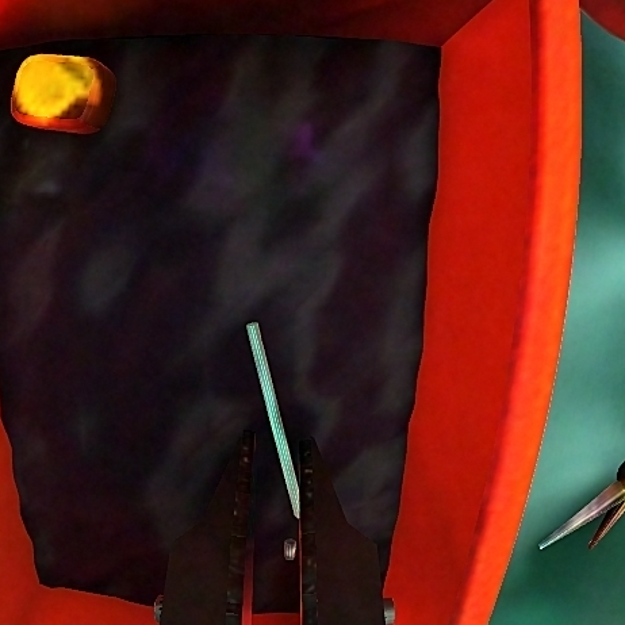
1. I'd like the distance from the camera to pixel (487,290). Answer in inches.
That's 3.5in.
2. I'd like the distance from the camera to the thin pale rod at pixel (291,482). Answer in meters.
That's 0.125m.
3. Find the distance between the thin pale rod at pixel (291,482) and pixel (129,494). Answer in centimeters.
Close to 4.4cm.
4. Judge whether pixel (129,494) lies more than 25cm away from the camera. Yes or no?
no
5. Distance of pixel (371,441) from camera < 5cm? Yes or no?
no
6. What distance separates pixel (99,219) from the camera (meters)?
Around 0.112m.
